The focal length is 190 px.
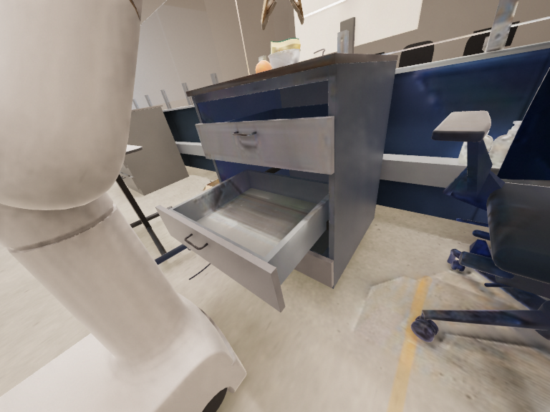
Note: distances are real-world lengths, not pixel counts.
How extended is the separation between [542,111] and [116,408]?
1.24 metres

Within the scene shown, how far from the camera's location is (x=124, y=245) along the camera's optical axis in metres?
0.39

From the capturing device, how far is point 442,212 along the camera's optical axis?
1051 millimetres

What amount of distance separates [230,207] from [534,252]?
2.948 ft

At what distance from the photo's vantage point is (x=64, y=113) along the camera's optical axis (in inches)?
7.64

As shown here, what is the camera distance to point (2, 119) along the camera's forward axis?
17.8 cm

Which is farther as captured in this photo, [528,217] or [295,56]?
[295,56]

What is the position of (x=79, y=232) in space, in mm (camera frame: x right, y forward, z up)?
(-330, 325, -45)

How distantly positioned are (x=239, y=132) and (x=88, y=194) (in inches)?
19.77

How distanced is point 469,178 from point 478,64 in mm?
564

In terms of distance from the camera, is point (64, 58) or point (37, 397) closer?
point (64, 58)

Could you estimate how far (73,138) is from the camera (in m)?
0.20

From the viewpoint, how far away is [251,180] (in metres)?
1.03

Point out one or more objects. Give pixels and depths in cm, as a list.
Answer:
- office chair [529,276]: 36.9 cm
- drawer [268,131]: 58.1 cm

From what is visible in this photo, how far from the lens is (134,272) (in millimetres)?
403

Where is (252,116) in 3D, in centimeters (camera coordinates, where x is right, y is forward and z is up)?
(-11.3, 95.9, 44.6)

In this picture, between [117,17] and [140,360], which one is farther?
[140,360]

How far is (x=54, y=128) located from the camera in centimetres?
19.1
